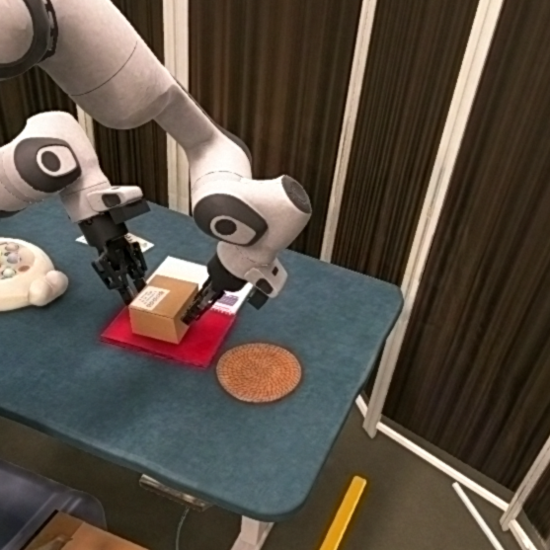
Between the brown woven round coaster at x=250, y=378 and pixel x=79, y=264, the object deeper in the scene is pixel x=79, y=264.
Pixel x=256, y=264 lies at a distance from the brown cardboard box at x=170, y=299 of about 0.22 m.
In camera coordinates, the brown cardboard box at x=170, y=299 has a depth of 1.12 m.
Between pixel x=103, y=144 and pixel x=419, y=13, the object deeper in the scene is pixel x=103, y=144.
